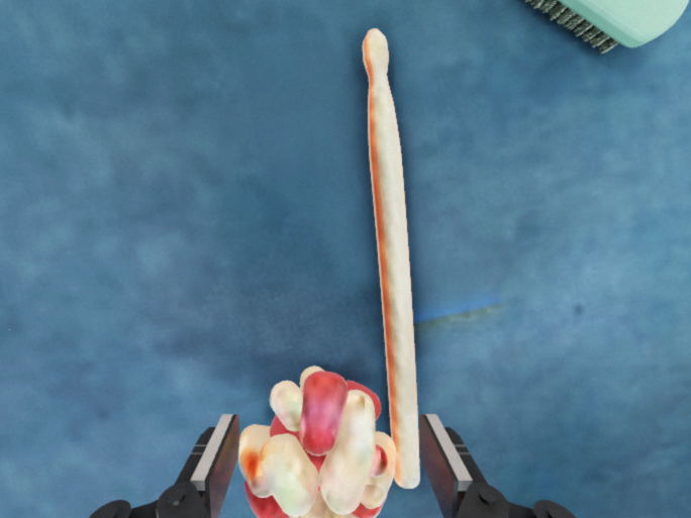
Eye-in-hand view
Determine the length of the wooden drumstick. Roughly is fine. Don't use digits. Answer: Twenty-four centimetres.
